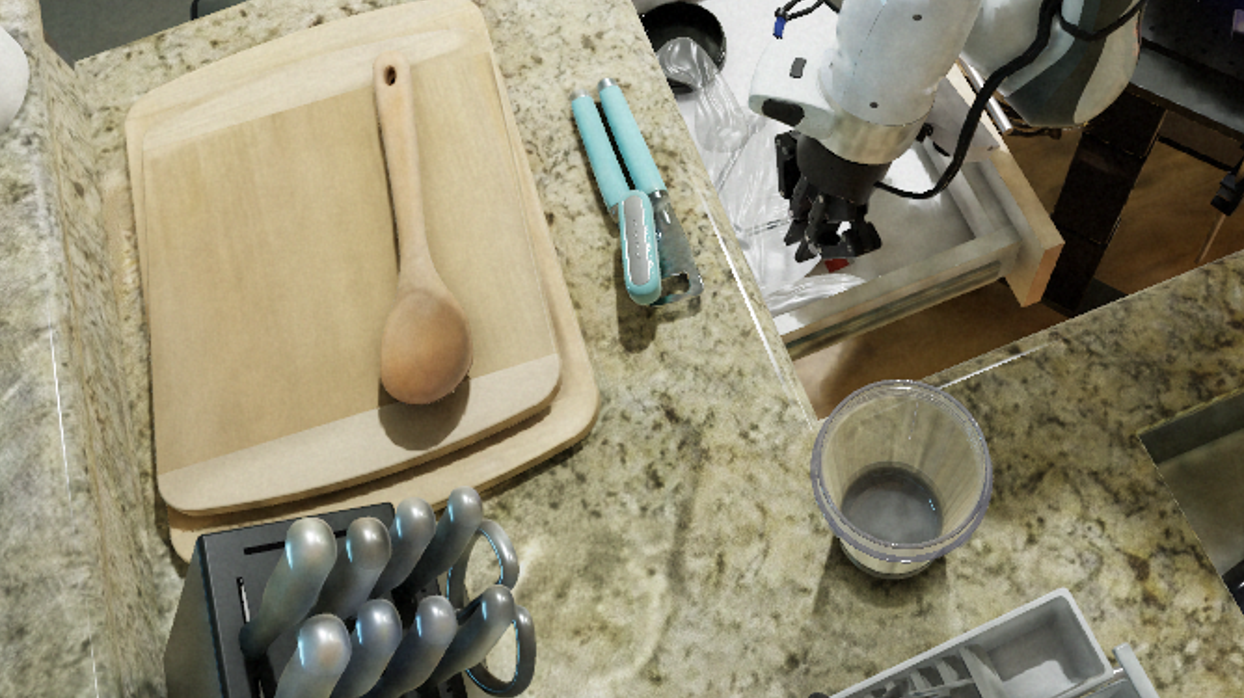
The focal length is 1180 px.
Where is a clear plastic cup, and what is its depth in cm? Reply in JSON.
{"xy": [878, 494], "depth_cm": 81.8}
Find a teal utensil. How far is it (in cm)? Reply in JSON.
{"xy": [654, 261], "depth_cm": 87.0}
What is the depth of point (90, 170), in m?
1.00
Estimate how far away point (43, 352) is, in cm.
80.6
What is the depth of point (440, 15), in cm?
103.5
